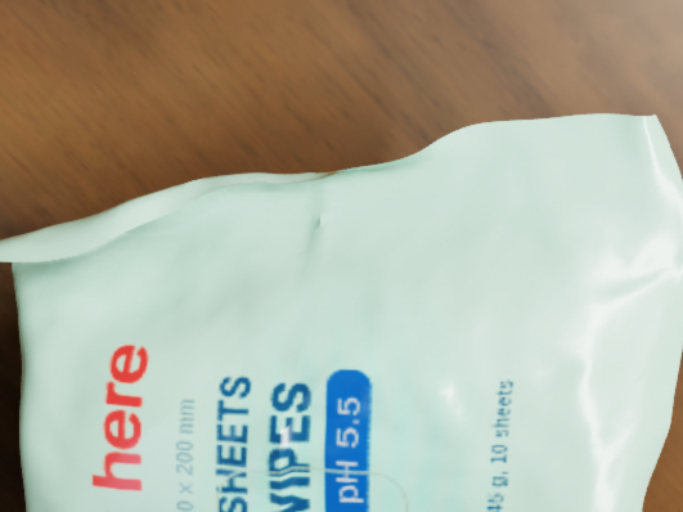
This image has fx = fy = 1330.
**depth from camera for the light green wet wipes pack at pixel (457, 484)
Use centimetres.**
14.8 cm

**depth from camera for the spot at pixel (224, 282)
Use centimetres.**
15.6 cm

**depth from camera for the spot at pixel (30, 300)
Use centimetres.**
16.3 cm

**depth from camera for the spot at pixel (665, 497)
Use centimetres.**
22.8 cm

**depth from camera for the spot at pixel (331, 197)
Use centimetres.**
15.5 cm

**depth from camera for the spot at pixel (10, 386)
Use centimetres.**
22.5 cm

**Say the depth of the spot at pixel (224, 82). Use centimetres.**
21.0 cm

